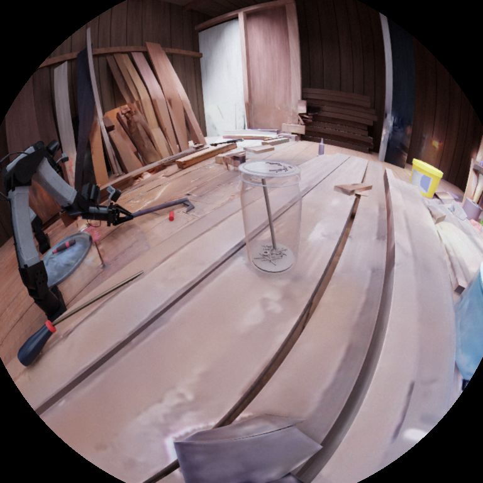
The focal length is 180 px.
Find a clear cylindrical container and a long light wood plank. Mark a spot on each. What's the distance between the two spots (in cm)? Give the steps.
Clear cylindrical container: at (271, 199), depth ~ 21.2 cm
Long light wood plank: at (220, 149), depth ~ 145.8 cm
Gap in the image plane ~ 78.1 cm
Depth gap = 145.8 - 21.2 = 124.6 cm
Total distance = sqrt(gap in the image plane**2 + depth gap**2) = sqrt(78.1**2 + 124.6**2) = 147.1 cm
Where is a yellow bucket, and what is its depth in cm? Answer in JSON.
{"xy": [422, 171], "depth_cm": 75.0}
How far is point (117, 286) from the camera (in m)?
0.254
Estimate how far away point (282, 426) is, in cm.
10.8
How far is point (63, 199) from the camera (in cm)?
36.0
